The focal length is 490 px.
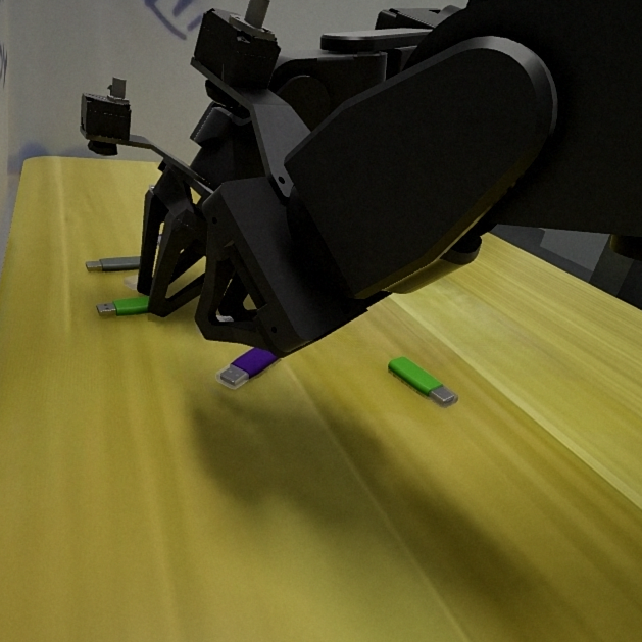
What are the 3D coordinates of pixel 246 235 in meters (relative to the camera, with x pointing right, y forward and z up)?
(-0.026, 0.173, 0.030)

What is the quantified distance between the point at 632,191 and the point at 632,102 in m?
0.02

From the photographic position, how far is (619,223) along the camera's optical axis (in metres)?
0.13

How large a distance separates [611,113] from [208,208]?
126 millimetres

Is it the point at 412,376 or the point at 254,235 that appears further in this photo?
the point at 412,376

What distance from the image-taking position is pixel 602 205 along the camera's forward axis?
12.7cm

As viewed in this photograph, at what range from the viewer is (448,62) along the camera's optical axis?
12.9 cm

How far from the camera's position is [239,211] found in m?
0.17

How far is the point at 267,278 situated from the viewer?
0.17m

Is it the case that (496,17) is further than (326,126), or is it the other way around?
(326,126)

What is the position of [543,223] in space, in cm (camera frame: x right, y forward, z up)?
(6.2, 13.6, 2.7)

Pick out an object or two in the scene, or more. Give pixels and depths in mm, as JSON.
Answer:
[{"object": "grey usb drive", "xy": [128, 265], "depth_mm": 431}, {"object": "green usb drive", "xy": [397, 367], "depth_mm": 349}]

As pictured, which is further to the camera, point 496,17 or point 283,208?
point 283,208

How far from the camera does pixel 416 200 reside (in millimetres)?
145

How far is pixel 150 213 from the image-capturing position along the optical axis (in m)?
0.37

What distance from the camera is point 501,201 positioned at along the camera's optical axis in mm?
141

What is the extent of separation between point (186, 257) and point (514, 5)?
0.32 meters

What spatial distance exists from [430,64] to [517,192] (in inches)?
1.66
